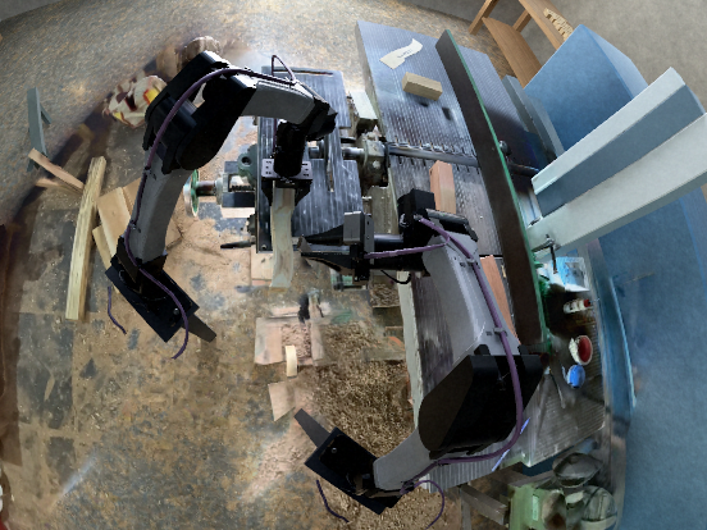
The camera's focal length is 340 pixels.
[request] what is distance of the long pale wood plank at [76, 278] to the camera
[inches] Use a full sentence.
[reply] The z-distance from the camera to the long pale wood plank at [76, 278] is 50.2 inches.
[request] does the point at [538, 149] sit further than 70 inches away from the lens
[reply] no
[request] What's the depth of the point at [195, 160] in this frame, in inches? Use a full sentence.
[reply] The point at [195, 160] has a depth from the camera of 14.1 inches.
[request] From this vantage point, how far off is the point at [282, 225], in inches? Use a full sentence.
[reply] The point at [282, 225] lies at roughly 27.1 inches from the camera.
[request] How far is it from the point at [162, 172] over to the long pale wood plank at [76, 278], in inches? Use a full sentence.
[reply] The long pale wood plank at [76, 278] lies at a distance from the point at [162, 172] of about 57.4 inches.
